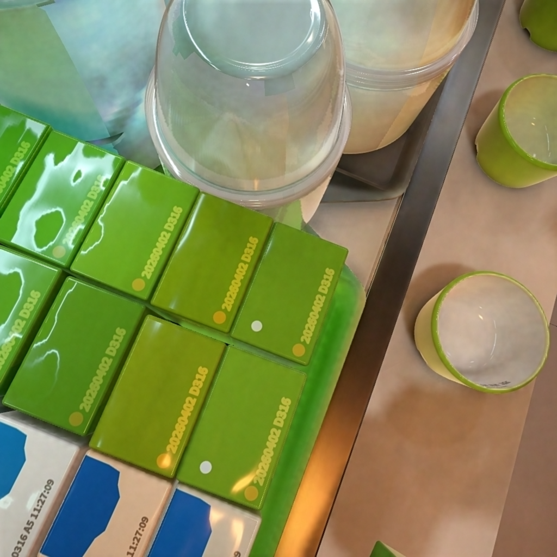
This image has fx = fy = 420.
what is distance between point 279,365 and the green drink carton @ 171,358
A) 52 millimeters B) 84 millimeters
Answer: A) 52 millimeters
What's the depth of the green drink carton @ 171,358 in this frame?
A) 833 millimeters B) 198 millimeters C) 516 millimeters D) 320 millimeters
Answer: B) 198 millimeters
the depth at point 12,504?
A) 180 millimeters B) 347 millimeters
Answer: A) 180 millimeters
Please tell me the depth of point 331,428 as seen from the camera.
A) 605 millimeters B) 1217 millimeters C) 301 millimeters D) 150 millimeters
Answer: C) 301 millimeters
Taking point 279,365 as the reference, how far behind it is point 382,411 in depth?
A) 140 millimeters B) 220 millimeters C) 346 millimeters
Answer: B) 220 millimeters
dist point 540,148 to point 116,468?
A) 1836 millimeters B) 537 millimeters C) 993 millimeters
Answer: B) 537 millimeters
